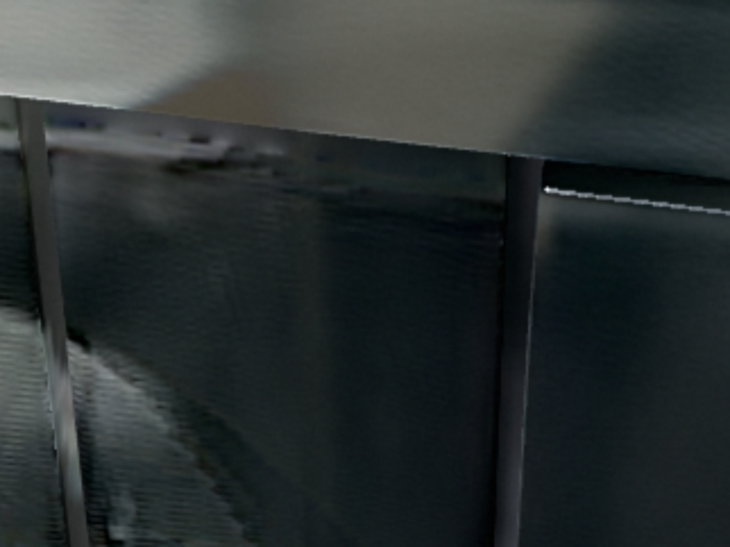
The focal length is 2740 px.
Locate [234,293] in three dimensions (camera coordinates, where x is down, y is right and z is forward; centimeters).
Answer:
(0.3, -2.1, 44.9)

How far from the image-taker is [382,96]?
386 millimetres

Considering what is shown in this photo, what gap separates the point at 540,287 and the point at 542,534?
0.052 metres

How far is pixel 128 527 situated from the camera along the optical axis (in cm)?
49.0

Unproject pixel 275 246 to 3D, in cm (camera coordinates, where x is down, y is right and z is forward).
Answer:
(-0.4, -1.4, 44.1)

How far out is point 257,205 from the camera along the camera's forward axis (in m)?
0.436

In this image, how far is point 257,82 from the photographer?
38.8 centimetres

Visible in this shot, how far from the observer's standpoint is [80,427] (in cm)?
47.5

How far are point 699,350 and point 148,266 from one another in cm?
9.7

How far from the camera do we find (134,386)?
0.466 meters

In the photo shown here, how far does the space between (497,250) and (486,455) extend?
0.046 m

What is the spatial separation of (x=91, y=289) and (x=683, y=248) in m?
0.111

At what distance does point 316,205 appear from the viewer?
436mm

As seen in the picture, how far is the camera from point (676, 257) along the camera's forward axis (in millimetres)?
389

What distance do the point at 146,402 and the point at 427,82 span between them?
0.109 metres

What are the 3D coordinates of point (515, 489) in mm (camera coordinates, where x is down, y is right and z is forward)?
(44, 31, 564)

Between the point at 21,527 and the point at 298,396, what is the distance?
0.234ft

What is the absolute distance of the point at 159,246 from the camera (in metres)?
0.444
